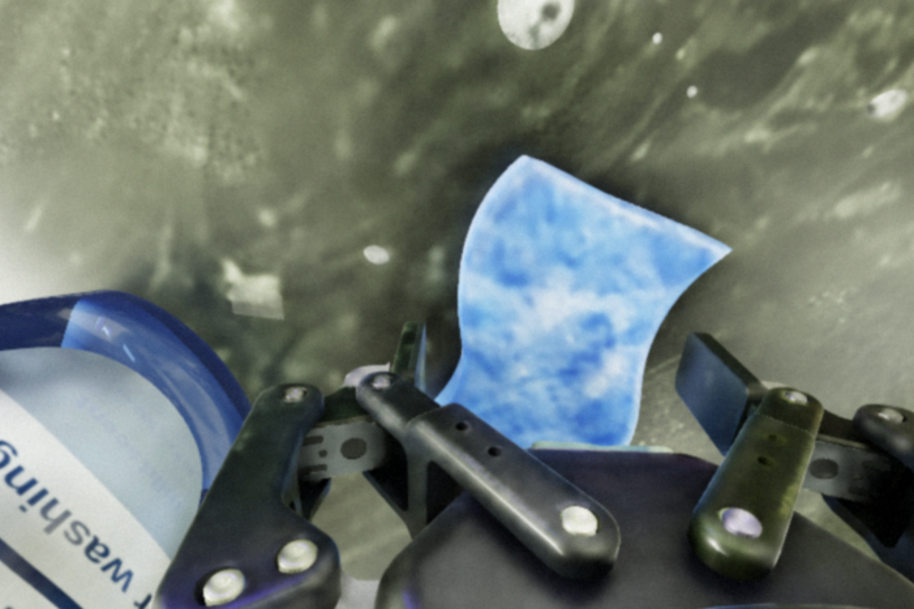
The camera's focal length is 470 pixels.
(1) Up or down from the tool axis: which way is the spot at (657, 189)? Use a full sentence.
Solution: In the gripper frame, the vertical direction toward the spot at (657, 189) is up.
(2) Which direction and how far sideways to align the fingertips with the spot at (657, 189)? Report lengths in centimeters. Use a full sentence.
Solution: Measured sideways from the fingers, the position of the spot at (657, 189) is 3.3 cm right.
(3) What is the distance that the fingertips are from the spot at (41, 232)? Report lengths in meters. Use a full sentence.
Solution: The spot at (41, 232) sits 0.179 m from the gripper's fingertips.
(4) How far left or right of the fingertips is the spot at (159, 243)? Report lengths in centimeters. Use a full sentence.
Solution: The lateral move that lines the hand up with the spot at (159, 243) is 13.5 cm left.
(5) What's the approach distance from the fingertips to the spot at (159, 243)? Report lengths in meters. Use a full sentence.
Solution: Depth-wise, along the approach, the spot at (159, 243) lies in front of the fingers by 0.006 m.
